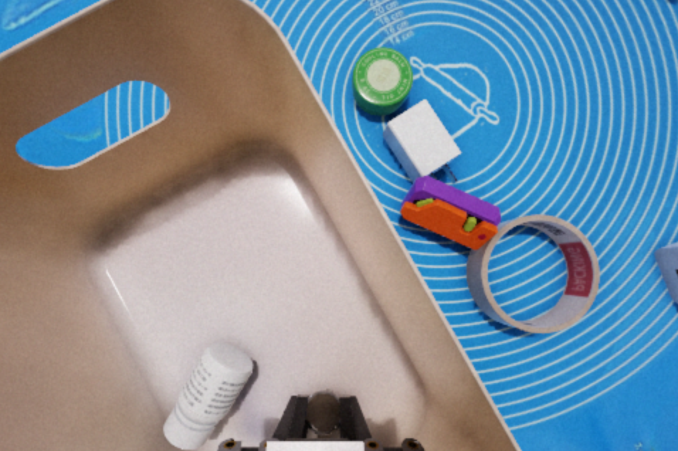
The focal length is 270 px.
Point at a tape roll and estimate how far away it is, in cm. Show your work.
Location: (578, 287)
Endpoints: (533, 215), (533, 333)
Apparent size = 333 - 215 = 118 px
Actual size ~ 8.4 cm
Depth = focal length * actual size / apparent size = 270 * 8.4 / 118 = 19.2 cm
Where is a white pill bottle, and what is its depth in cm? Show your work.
Location: (231, 366)
Endpoints: (191, 374), (235, 400)
Apparent size = sqrt((235 - 191)**2 + (400 - 374)**2) = 51 px
Actual size ~ 3.4 cm
Depth = focal length * actual size / apparent size = 270 * 3.4 / 51 = 18.0 cm
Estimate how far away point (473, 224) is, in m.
0.187
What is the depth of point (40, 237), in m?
0.171
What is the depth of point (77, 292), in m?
0.186
